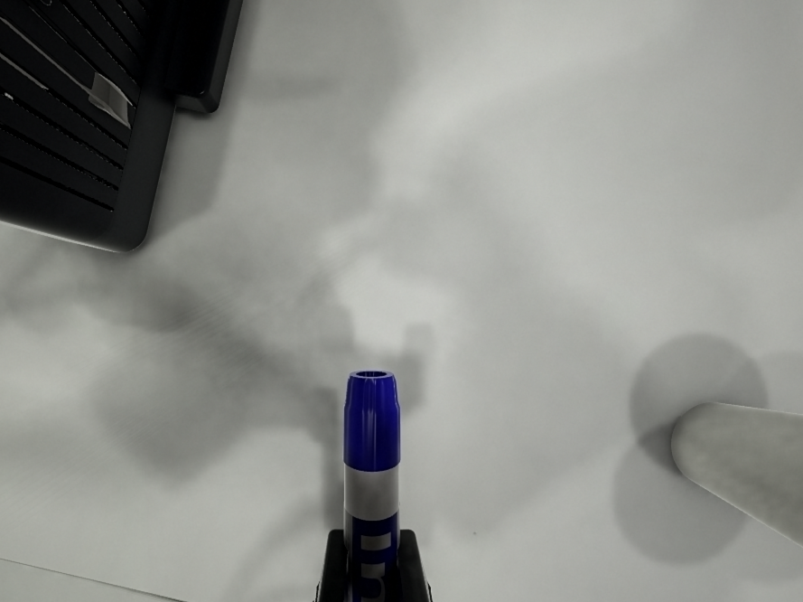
**For the TCP to reach the black container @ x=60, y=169, what translation is needed in the TCP frame?**
4.8 inches to the left / 5.5 inches up / 0.6 inches forward

